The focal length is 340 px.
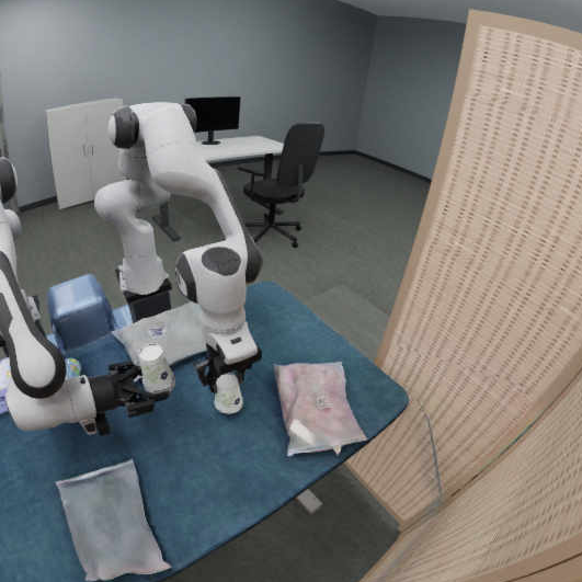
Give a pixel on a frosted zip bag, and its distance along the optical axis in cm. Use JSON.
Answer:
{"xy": [307, 428], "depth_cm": 74.1}

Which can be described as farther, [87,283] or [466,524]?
[87,283]

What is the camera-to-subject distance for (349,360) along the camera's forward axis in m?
0.993

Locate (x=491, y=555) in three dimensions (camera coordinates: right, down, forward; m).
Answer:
(0.275, 0.369, 0.320)

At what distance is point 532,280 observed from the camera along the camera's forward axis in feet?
1.921

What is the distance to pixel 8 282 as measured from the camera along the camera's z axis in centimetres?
42.9

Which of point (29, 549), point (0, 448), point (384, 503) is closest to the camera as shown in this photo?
point (29, 549)

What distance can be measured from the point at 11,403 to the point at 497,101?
3.552ft

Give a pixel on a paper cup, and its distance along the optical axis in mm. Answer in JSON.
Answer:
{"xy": [159, 377], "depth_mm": 659}

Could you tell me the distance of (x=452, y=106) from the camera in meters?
0.609

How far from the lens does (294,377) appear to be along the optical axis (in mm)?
873

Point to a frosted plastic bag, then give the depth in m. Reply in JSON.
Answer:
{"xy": [123, 538], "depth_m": 0.474}

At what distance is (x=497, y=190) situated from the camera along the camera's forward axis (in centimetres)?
59.5

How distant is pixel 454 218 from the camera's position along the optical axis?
700 mm

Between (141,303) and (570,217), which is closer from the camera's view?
(570,217)

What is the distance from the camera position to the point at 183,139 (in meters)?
0.618

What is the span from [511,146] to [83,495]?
3.691 ft

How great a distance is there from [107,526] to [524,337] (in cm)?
94.6

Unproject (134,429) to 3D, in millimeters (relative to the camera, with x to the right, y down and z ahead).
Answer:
(-381, 330, 727)

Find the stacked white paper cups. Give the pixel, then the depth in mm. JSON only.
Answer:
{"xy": [226, 388], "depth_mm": 752}

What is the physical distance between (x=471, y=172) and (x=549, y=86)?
0.845 ft
